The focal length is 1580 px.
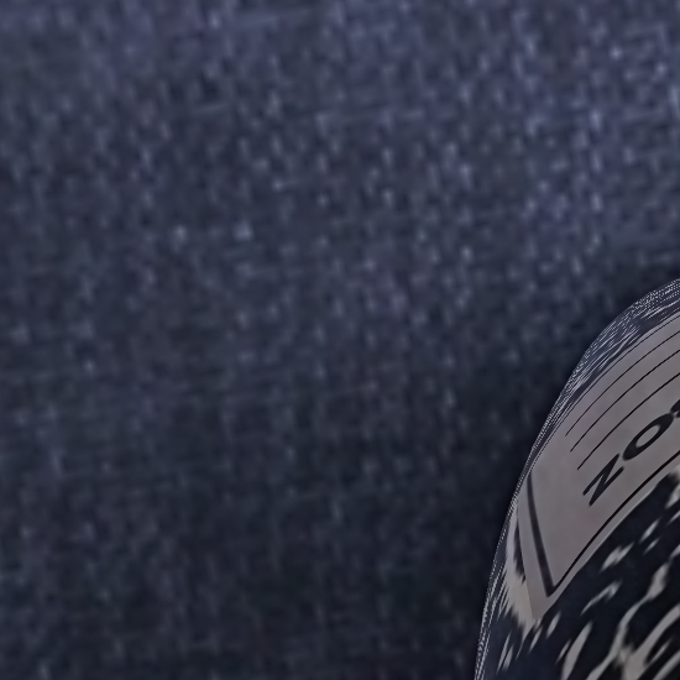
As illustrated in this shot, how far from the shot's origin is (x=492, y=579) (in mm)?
150

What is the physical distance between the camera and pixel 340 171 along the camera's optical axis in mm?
233

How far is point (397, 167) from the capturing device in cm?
23.2

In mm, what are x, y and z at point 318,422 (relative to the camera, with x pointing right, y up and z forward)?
(-3, -12, 240)

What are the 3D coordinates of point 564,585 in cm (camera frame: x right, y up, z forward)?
(1.6, -1.7, 11.0)

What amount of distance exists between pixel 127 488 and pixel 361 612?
0.04 m

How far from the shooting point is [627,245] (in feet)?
0.76

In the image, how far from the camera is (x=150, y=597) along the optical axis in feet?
0.81

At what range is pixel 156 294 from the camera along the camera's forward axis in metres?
0.24

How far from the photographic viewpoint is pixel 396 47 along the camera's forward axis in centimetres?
22.9

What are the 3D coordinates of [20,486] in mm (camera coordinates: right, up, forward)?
(-48, -22, 245)

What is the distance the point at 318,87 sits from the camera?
23.1 cm

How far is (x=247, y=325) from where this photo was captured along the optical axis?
238 mm
